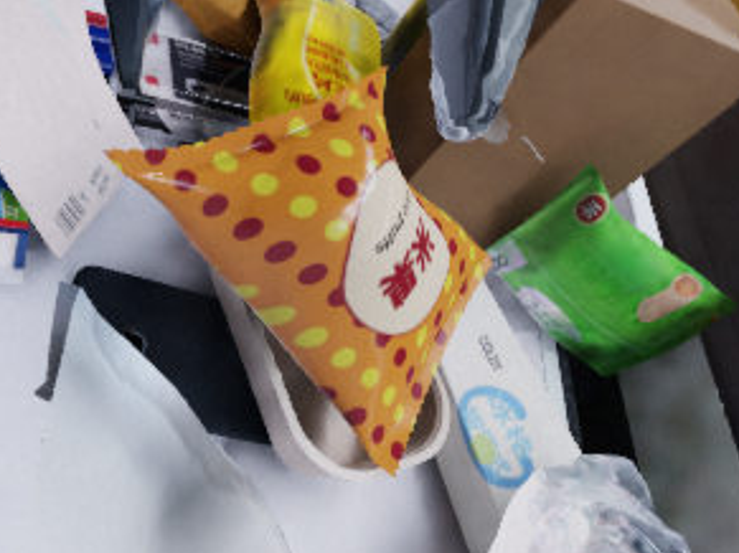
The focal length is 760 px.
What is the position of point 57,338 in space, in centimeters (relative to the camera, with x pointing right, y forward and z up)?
(-5.0, 11.8, -1.0)

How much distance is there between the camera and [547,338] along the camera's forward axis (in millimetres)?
615

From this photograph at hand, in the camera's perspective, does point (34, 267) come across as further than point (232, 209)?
Yes

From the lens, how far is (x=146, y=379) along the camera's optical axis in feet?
0.319

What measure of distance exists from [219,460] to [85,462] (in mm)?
32

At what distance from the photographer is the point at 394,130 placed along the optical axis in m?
0.533

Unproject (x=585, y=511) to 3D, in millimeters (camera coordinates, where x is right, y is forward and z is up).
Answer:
(100, 369, -109)

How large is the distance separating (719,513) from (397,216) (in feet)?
1.173

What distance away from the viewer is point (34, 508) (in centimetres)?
6.7

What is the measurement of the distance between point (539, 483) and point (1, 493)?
266 mm

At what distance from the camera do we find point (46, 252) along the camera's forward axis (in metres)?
0.410

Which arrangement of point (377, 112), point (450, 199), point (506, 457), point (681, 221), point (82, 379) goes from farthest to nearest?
point (681, 221)
point (450, 199)
point (506, 457)
point (377, 112)
point (82, 379)

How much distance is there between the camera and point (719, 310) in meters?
0.589

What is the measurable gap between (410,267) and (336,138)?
7.1cm

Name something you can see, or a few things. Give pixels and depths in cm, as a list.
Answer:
- green package [641,310]: 56.5 cm
- flat sheet [3,6]: 38.7 cm

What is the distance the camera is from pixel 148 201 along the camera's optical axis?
468mm

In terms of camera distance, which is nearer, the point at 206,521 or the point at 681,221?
the point at 206,521

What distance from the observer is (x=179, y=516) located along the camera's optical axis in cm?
9.4
